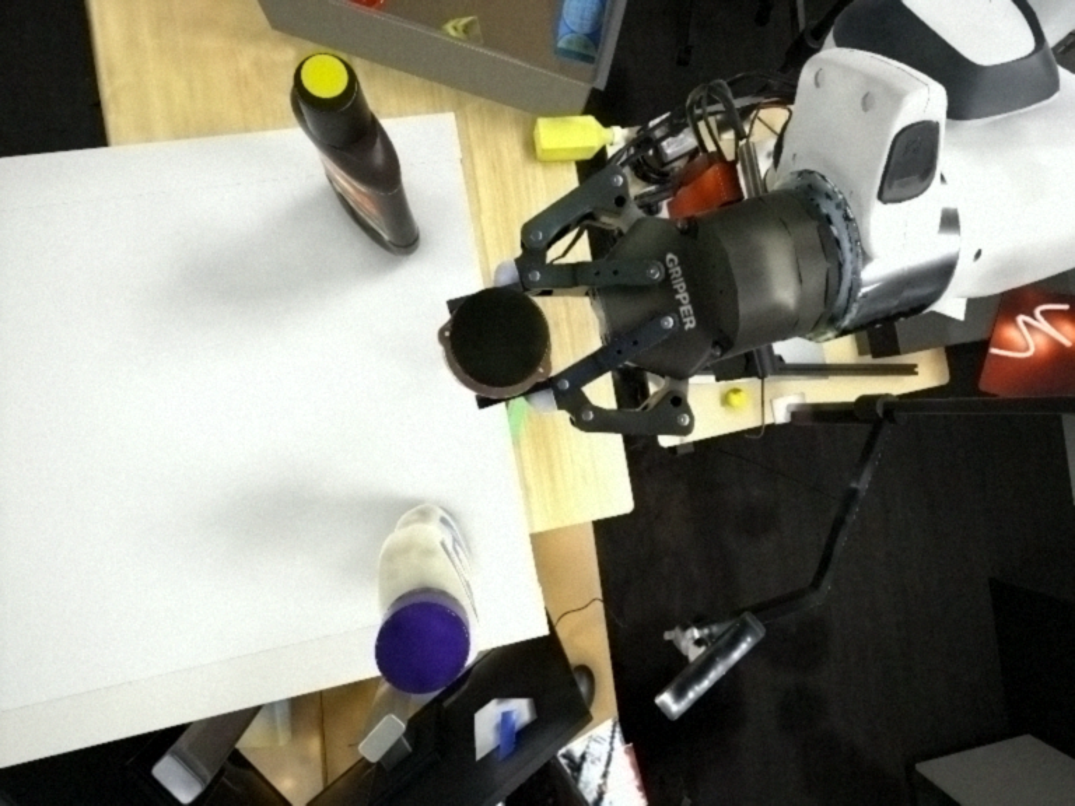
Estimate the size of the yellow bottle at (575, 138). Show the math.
True size ≈ 13.6 cm
Endpoints: (535, 140), (621, 136)
Size in pixels = sqrt((621 - 535)^2 + (140 - 136)^2) = 86 px
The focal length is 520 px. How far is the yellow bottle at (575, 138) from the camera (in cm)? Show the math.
Distance = focal length * true size / size in pixels = 520 * 13.6 / 86 = 82.2 cm
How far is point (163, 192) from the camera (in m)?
0.371
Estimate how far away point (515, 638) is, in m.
0.394
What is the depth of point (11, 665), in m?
0.350
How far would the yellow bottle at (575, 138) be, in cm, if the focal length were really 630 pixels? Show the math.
Distance = focal length * true size / size in pixels = 630 * 13.6 / 86 = 99.6 cm
